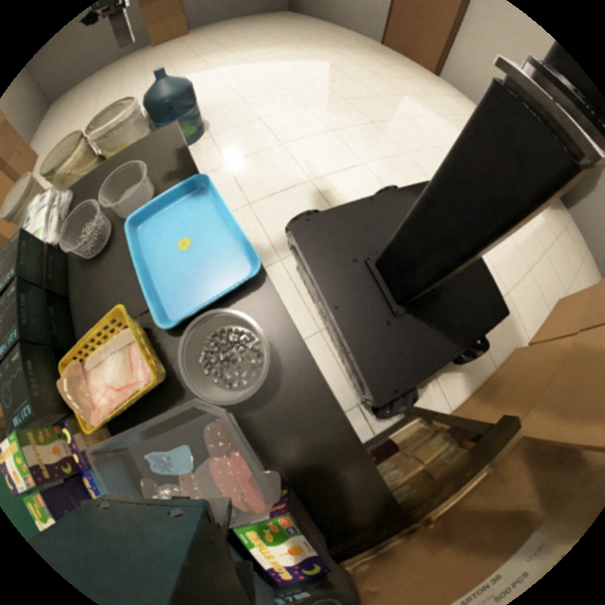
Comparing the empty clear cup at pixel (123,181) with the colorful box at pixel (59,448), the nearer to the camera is the colorful box.
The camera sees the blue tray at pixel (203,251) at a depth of 15.5 inches.
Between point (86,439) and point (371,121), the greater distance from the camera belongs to point (371,121).
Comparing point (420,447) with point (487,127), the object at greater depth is point (420,447).
